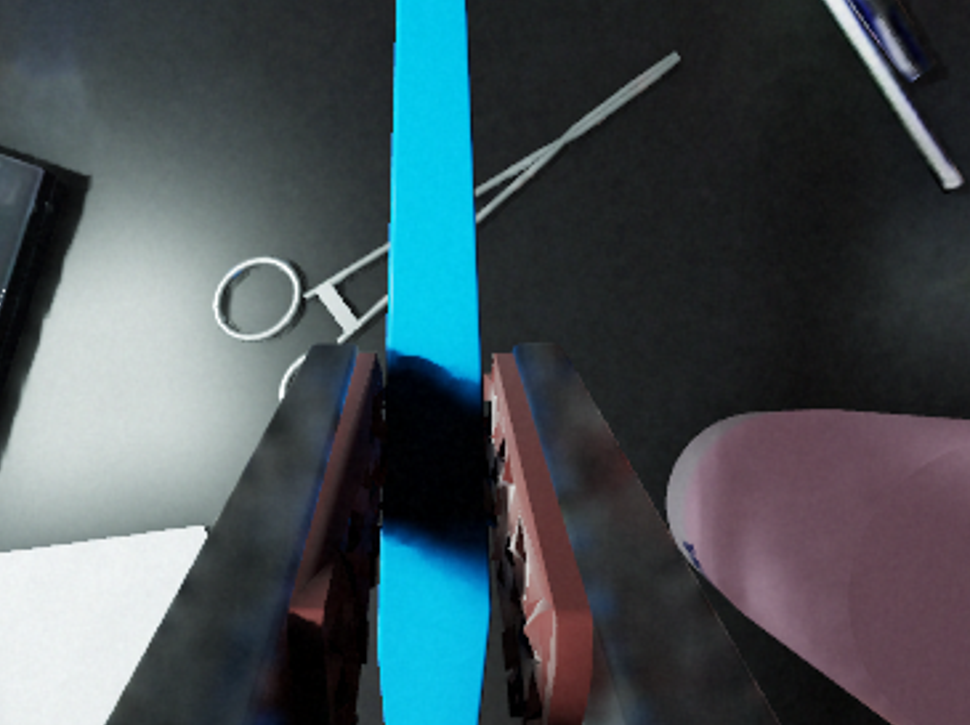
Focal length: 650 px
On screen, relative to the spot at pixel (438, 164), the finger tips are lower.
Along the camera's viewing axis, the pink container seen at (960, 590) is 90 mm out.
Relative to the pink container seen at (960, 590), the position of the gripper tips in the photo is higher.
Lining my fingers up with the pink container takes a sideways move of 73 mm right.
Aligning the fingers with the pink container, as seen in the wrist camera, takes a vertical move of 29 mm down.
